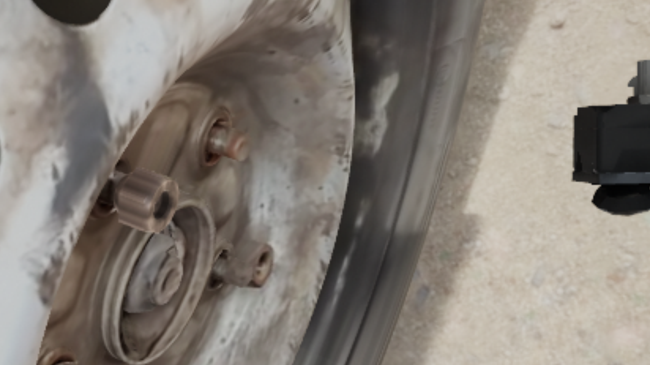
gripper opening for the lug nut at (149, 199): 0.022 m
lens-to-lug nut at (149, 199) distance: 0.285 m
